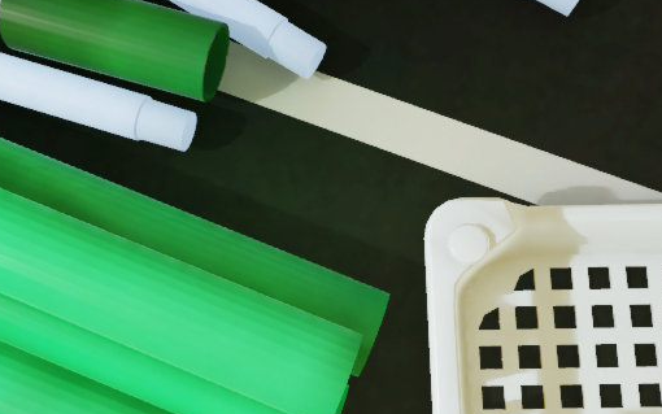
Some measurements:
- the white basket at x=479, y=247 vs pixel x=588, y=348 farther: Pixel x=588, y=348.
- measured depth of the short green rod at x=177, y=60: 24 centimetres.
- depth at pixel x=260, y=397: 20 centimetres.
- straight-line distance the white rod at x=44, y=90 to the long green rod at x=162, y=292: 10 centimetres.
- the white rod at x=44, y=90 camera depth: 25 centimetres.
- pixel x=600, y=405 vs the long green rod at x=162, y=292 nearer: The long green rod at x=162, y=292.
